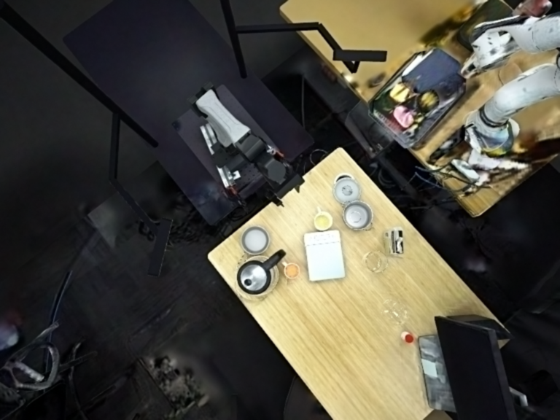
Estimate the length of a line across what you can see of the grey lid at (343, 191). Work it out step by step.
Actual span ≈ 12.0 cm
Opposite edges: (333, 195), (359, 185)
Span in the image = √((359 − 333)² + (195 − 185)²) = 28 px
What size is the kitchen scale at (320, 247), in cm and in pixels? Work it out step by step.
Actual span ≈ 19.5 cm
Opposite edges: (321, 232), (327, 279)
Span in the image = √((327 − 321)² + (279 − 232)²) = 47 px
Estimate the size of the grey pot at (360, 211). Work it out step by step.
Actual span ≈ 12.5 cm
Opposite edges: (357, 200), (357, 230)
Span in the image = 230 − 200 = 30 px
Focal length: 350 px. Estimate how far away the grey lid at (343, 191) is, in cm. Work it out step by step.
Depth = focal length × actual span ÷ span in the image = 350 × 12.0 ÷ 28 = 150.0 cm
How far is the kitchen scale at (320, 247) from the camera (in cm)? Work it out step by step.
Depth = focal length × actual span ÷ span in the image = 350 × 19.5 ÷ 47 = 145.2 cm
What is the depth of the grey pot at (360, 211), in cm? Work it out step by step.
Depth = focal length × actual span ÷ span in the image = 350 × 12.5 ÷ 30 = 145.8 cm
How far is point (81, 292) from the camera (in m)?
2.274
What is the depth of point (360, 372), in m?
1.388
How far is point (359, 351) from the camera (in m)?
1.400
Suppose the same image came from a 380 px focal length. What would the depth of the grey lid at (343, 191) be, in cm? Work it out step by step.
Depth = focal length × actual span ÷ span in the image = 380 × 12.0 ÷ 28 = 162.9 cm
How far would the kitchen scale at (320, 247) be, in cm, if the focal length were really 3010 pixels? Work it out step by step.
Depth = focal length × actual span ÷ span in the image = 3010 × 19.5 ÷ 47 = 1248.8 cm
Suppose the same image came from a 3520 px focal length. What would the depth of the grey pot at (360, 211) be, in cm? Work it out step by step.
Depth = focal length × actual span ÷ span in the image = 3520 × 12.5 ÷ 30 = 1466.7 cm
